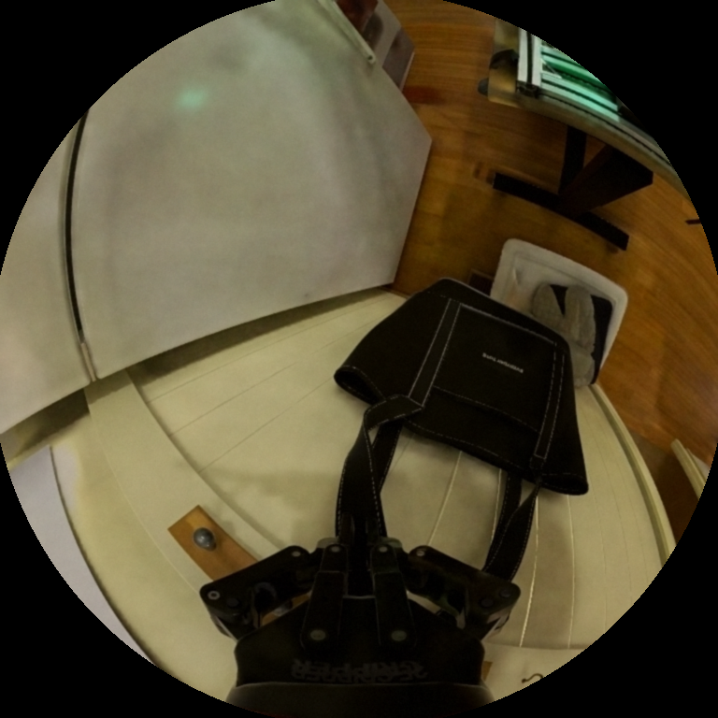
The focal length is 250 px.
* **depth to the spot at pixel (x=371, y=215):** 696 millimetres
* **measured depth of the black bag @ (x=467, y=351):** 407 millimetres
* **the fridge door @ (x=214, y=138) distance to camera:** 220 millimetres
* **the white plastic bin lid @ (x=527, y=277) depth value:** 766 millimetres
* **range the black bag @ (x=467, y=351) to the spot at pixel (x=170, y=261):** 489 millimetres
* **the spot at pixel (x=319, y=91) z-depth:** 291 millimetres
